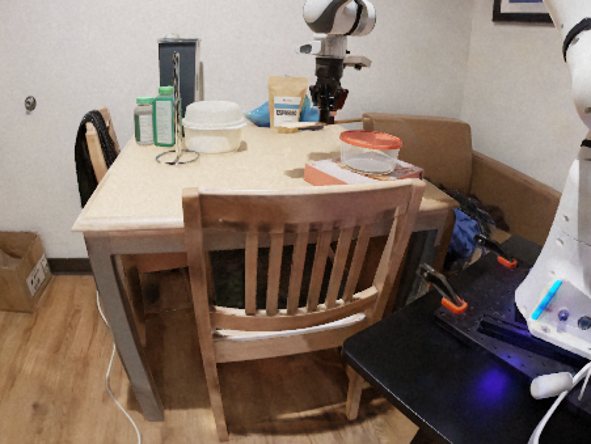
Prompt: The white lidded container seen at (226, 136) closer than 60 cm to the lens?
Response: No.

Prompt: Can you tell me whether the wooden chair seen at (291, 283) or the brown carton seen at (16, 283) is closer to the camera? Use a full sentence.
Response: The wooden chair seen at (291, 283) and the brown carton seen at (16, 283) differ in depth, and the closer of them is the wooden chair.

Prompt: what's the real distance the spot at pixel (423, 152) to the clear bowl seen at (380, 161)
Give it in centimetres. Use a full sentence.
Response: Taking depth into account, the spot at pixel (423, 152) and the clear bowl seen at (380, 161) are 84 cm apart.

